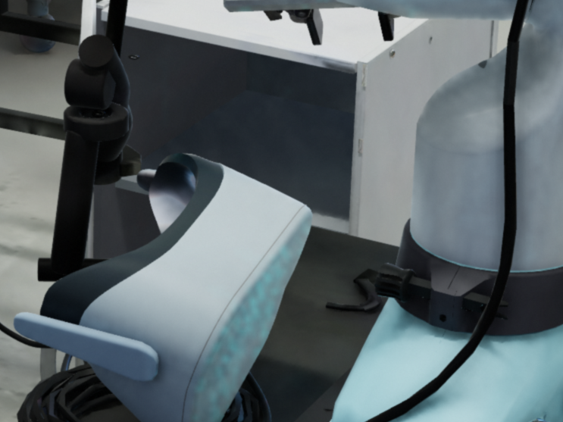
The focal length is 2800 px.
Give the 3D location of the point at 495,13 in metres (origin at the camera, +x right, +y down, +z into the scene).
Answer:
(0.121, -0.112, 1.584)

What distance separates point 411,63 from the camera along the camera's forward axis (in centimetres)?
236.2

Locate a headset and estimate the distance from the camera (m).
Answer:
(193, 319), 1.724 m

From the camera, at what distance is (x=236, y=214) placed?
180.0 cm

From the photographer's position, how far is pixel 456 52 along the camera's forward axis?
2.45m

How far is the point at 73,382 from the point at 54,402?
0.069 ft

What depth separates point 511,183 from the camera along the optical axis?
158.6cm

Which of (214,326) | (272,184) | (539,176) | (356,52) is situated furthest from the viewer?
(272,184)

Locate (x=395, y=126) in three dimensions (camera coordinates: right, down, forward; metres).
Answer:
(0.097, -0.071, 2.362)

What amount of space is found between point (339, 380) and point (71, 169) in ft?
0.80

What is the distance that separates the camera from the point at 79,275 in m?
1.74

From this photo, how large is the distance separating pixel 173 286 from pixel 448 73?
2.510 ft

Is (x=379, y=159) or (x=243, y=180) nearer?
(x=243, y=180)

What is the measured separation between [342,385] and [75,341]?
22.5 cm

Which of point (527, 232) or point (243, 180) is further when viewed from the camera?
point (243, 180)

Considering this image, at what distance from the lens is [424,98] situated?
7.900 ft

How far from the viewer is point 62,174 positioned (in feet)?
6.45

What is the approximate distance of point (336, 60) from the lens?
2.29m
